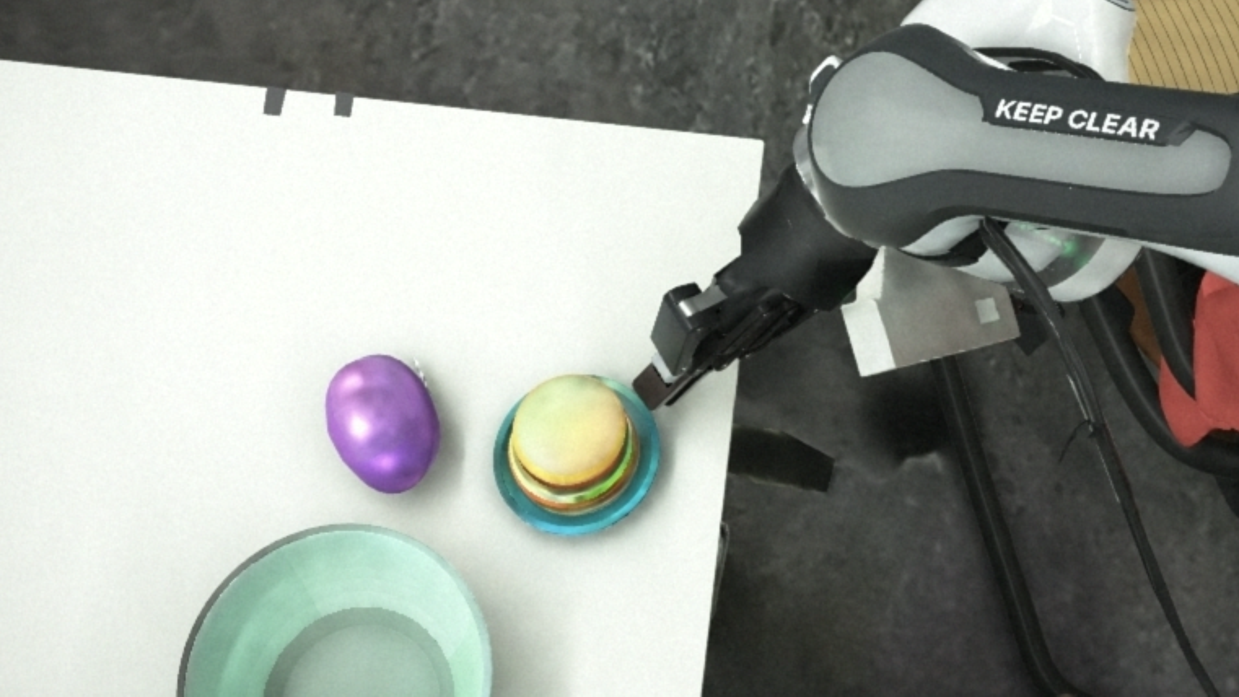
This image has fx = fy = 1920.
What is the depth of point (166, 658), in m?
1.07
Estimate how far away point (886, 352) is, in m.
0.94
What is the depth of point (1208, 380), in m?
1.24
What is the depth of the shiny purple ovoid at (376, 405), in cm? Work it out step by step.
Actual size: about 7.9 cm
Edge pixels: (358, 360), (410, 490)
Apparent size = sqrt((410 - 358)^2 + (490 - 360)^2) = 140 px
Distance = focal length * actual size / apparent size = 1920 * 7.9 / 140 = 108.3 cm
